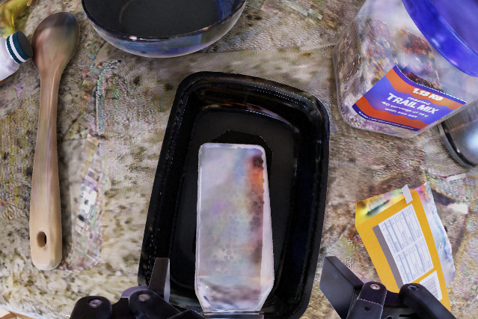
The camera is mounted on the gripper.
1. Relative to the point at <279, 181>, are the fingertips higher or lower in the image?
lower
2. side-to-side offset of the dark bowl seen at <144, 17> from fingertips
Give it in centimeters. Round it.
9 centimeters to the left
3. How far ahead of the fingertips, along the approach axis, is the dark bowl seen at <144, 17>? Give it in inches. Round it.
around 8 inches
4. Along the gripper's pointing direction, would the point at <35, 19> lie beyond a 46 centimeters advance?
no
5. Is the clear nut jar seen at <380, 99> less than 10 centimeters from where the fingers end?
no
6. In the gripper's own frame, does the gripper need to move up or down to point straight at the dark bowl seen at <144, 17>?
up
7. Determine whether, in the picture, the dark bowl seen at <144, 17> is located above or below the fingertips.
above
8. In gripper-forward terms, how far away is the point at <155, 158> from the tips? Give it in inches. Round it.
around 5 inches
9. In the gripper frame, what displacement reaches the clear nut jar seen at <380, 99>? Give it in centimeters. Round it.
14 centimeters to the right, then 11 centimeters up, then 9 centimeters forward
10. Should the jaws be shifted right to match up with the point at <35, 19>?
no
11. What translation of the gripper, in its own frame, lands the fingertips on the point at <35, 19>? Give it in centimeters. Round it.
25 centimeters to the left, then 24 centimeters up, then 22 centimeters forward
